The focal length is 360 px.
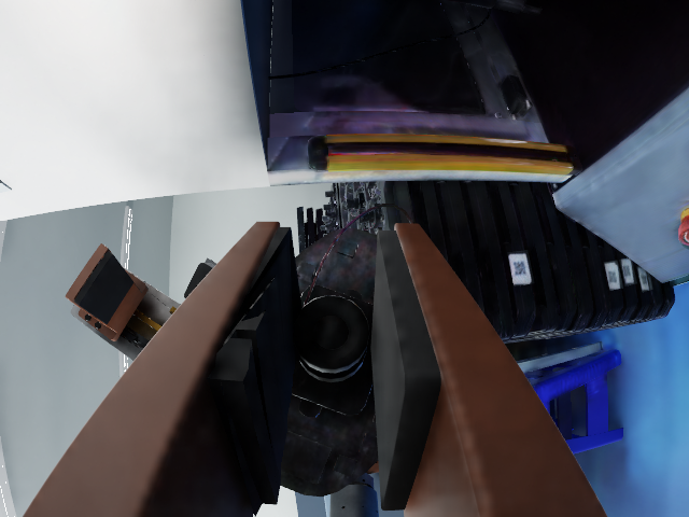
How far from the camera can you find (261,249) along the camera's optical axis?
4.9 centimetres

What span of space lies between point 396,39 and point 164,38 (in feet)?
1.120

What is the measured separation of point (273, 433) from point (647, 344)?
154.6 centimetres

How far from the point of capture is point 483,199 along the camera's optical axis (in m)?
0.352

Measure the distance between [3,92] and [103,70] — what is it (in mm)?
75

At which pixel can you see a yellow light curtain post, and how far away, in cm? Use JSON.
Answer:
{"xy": [510, 154], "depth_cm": 30.8}

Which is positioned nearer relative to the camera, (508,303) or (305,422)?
(305,422)

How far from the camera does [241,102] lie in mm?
198

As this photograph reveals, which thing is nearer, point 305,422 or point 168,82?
point 305,422

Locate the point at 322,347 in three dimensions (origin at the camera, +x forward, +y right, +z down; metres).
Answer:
(0.062, -0.004, 0.016)

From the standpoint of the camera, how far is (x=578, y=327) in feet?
1.132

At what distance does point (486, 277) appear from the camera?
1.117ft

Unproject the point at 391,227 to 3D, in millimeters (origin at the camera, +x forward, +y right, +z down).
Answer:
(346, 46, -30)

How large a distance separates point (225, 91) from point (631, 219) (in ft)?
1.324

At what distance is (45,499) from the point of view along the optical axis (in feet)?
0.044

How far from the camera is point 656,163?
0.746ft

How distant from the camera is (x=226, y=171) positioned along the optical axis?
27.5 centimetres

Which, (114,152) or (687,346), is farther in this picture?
(687,346)
